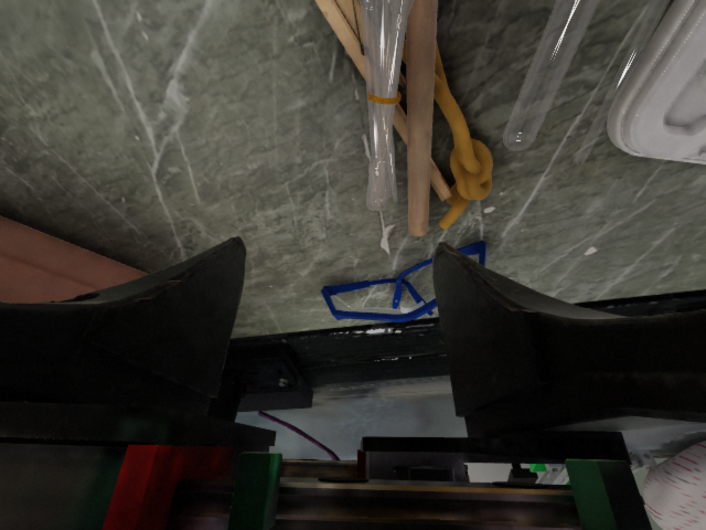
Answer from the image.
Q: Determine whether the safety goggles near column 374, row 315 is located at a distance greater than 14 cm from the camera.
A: yes
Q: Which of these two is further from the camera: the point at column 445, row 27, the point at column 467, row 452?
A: the point at column 445, row 27
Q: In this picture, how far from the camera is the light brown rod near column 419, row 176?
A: approximately 21 cm
